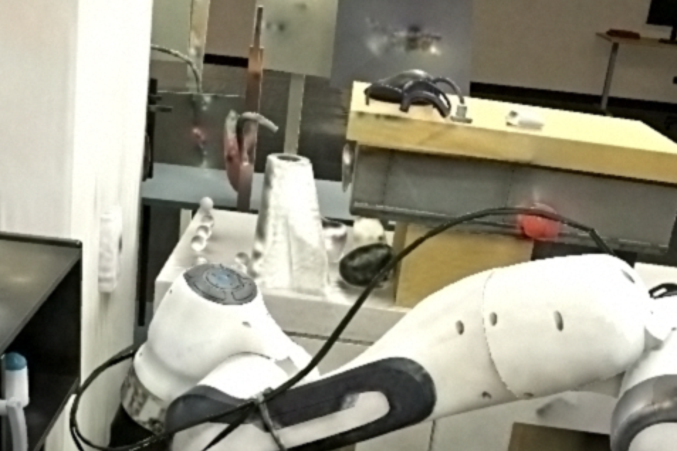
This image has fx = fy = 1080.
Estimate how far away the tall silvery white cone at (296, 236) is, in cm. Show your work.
Real size: about 19.5 cm
Edges: (288, 289), (309, 163)
Size in pixels = sqrt((309 - 288)^2 + (289 - 163)^2) = 128 px
Distance = focal length * real size / size in pixels = 1080 * 19.5 / 128 = 164.5 cm
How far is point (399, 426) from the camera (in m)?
0.870
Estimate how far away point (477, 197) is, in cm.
156.6
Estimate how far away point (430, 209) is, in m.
1.577
